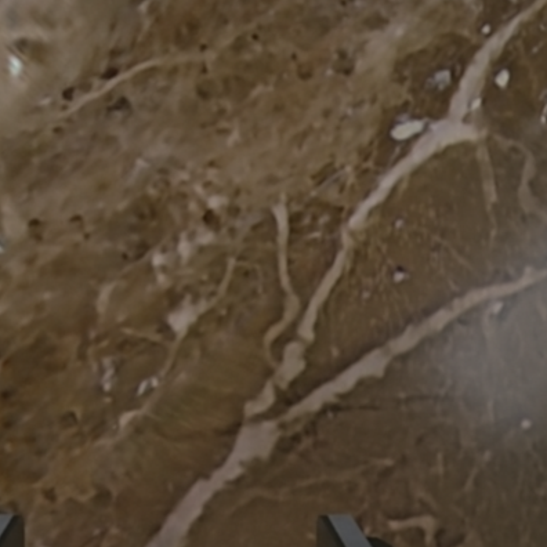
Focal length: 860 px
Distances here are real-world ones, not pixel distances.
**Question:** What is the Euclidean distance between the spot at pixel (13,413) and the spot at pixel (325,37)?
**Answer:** roughly 13.5 centimeters

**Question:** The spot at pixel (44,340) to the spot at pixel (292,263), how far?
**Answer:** roughly 7.2 centimeters

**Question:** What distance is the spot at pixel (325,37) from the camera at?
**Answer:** roughly 23.8 centimeters

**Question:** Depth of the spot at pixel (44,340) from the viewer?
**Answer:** roughly 23.3 centimeters

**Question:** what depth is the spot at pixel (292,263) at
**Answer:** roughly 23.9 centimeters

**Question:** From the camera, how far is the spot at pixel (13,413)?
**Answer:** roughly 23.2 centimeters

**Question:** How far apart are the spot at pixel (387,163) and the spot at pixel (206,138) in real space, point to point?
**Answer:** roughly 5.0 centimeters

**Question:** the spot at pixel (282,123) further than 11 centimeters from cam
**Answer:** yep

